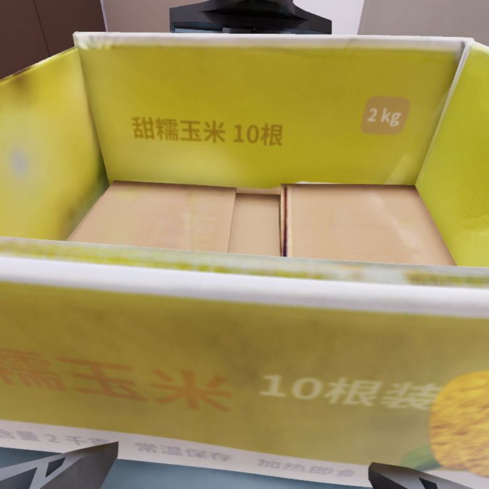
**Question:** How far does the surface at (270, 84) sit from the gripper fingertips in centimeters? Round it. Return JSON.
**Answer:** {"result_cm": 26}

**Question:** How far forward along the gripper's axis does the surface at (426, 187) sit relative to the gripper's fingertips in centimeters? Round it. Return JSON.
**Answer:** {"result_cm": 18}

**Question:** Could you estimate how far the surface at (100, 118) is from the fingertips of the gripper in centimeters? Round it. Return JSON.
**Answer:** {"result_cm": 29}

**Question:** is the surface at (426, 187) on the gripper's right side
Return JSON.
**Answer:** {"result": true}

